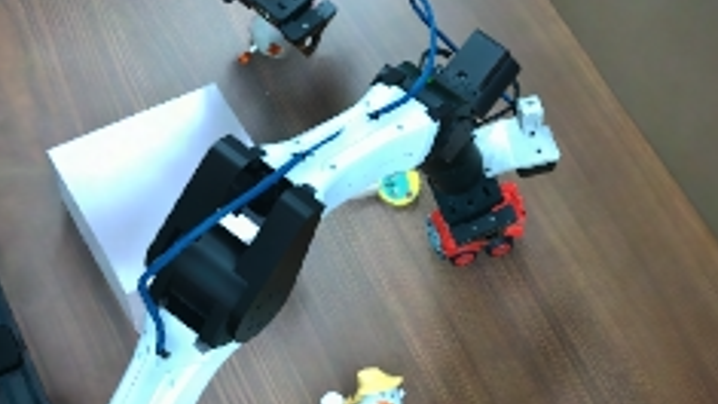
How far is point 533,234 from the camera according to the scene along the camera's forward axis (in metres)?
1.290

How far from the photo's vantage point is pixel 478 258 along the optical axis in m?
1.270

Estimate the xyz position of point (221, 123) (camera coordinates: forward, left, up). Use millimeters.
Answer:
(1233, 143, 81)

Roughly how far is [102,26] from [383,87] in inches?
22.43

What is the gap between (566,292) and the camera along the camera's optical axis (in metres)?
1.254

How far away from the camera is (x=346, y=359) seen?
1.200m

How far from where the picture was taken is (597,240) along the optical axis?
4.234 ft

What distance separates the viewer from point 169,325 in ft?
2.786

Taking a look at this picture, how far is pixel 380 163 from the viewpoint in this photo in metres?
0.915

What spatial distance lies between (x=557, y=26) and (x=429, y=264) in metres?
0.386

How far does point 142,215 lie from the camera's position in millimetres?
1170

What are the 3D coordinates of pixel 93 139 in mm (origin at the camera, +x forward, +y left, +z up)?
(1215, 272, 63)

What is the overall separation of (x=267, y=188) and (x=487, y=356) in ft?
1.580

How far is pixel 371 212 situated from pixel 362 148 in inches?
16.32

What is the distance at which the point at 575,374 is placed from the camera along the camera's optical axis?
1.202m

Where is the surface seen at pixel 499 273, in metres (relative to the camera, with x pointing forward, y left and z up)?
(1.262, -0.156, -0.079)
